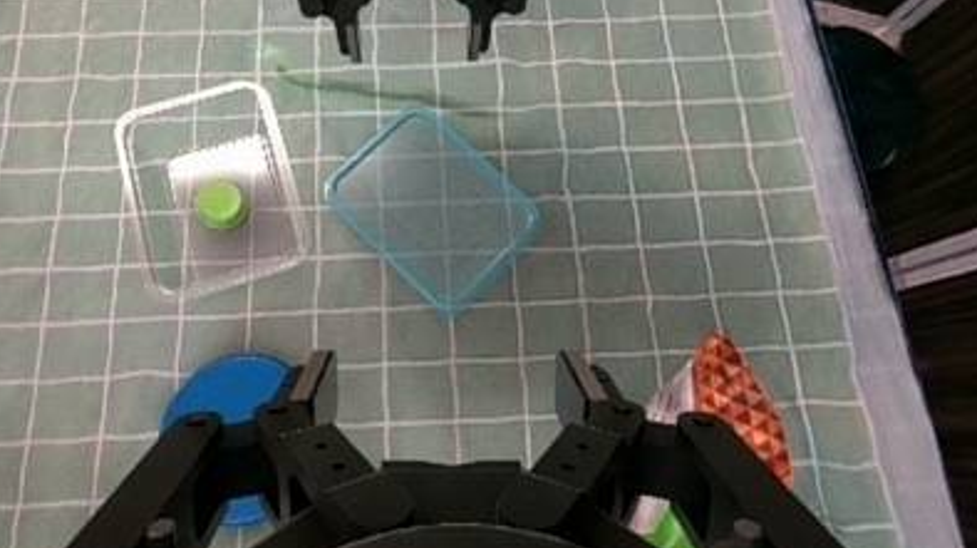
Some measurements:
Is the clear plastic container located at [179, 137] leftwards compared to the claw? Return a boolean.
True
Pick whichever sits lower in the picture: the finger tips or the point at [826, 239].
The finger tips
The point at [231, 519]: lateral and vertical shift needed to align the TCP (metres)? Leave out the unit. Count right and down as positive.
(-0.133, 0.171)
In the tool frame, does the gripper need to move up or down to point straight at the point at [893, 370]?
down
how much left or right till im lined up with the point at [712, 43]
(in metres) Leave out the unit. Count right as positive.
0.226
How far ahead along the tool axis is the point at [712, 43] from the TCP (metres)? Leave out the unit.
0.344
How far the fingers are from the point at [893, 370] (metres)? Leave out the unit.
0.397
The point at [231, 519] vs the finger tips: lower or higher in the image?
Lower
